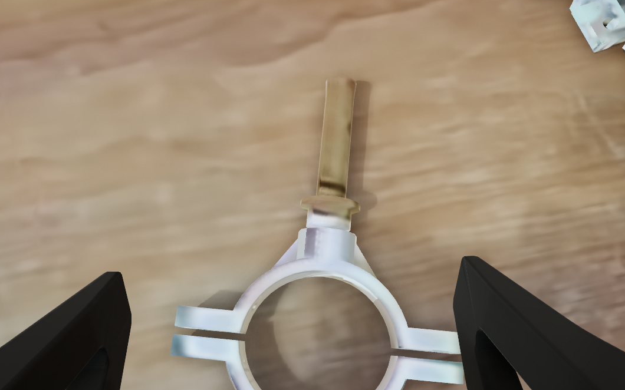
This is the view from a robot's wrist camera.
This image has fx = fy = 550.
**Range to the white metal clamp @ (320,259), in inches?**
7.4 inches

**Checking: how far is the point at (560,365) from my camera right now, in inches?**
2.8 inches

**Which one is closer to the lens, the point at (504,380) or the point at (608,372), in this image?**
The point at (608,372)

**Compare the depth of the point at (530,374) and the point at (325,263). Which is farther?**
The point at (325,263)

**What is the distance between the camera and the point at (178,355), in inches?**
7.1 inches

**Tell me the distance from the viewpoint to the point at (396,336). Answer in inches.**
7.1 inches

